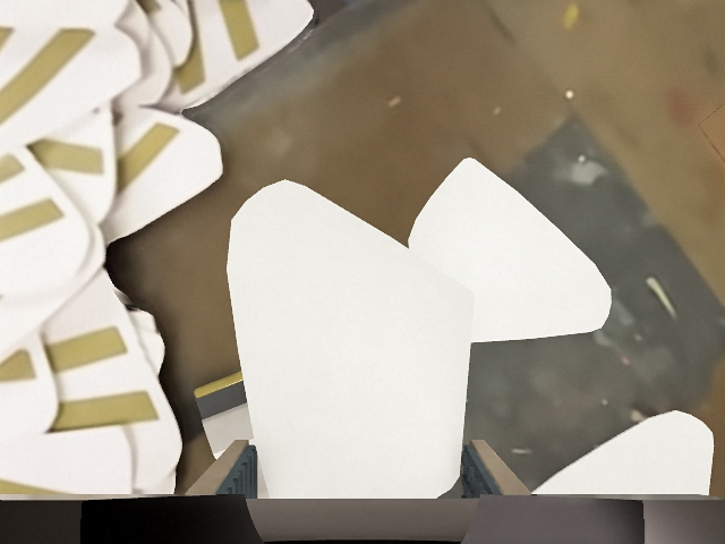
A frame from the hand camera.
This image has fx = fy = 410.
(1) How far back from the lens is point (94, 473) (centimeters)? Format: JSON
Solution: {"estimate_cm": 17.9}
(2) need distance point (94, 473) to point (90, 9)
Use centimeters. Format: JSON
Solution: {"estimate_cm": 21.6}
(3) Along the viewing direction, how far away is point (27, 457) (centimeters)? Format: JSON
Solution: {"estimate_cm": 17.3}
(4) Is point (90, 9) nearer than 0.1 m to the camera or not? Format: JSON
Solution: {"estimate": false}
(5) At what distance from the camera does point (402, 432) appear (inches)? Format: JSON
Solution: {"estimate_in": 4.7}
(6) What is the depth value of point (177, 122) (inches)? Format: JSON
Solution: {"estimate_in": 8.0}
